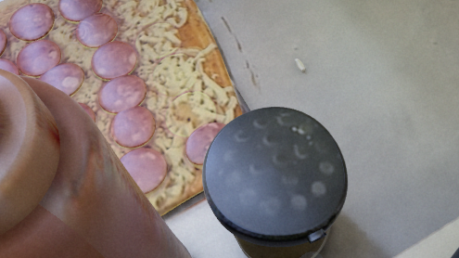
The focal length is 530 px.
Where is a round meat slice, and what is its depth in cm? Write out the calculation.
Pixel: (116, 63)
Edges: (91, 66), (135, 52)
Size in the image = sqrt((135 - 91)^2 + (66 - 52)^2) = 46 px
True size ≈ 3.5 cm
Depth = focal length * true size / size in the image = 530 * 3.5 / 46 = 40.3 cm
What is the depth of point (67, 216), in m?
0.160
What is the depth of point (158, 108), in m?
0.402
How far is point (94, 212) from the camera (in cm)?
16.8
